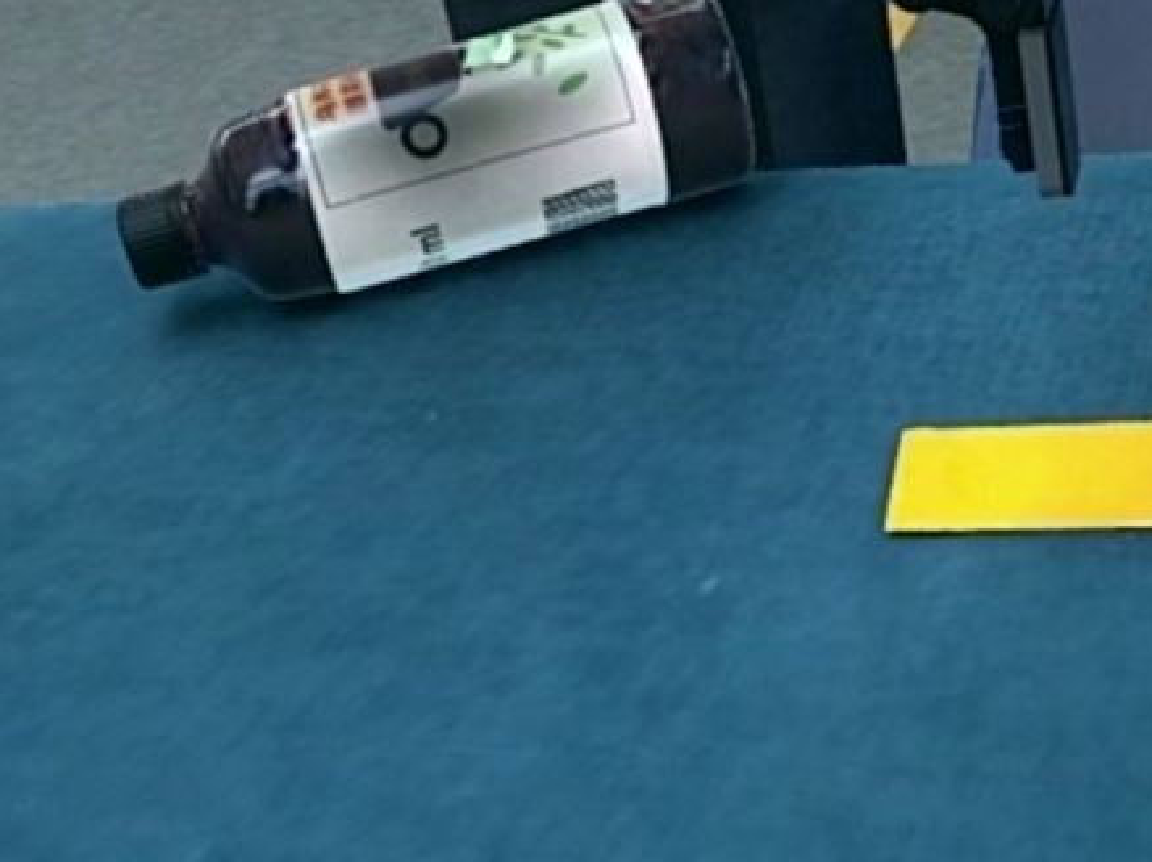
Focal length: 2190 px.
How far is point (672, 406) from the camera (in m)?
0.59
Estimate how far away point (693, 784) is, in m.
0.46
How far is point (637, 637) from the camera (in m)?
0.51
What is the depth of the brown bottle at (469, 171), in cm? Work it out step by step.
Actual size ~ 6.2 cm
Opposite edges: (434, 49), (491, 249)
Size in pixels = sqrt((491 - 434)**2 + (249 - 49)**2) = 208 px
Distance from the camera = focal length * actual size / size in pixels = 2190 * 6.2 / 208 = 65.3 cm
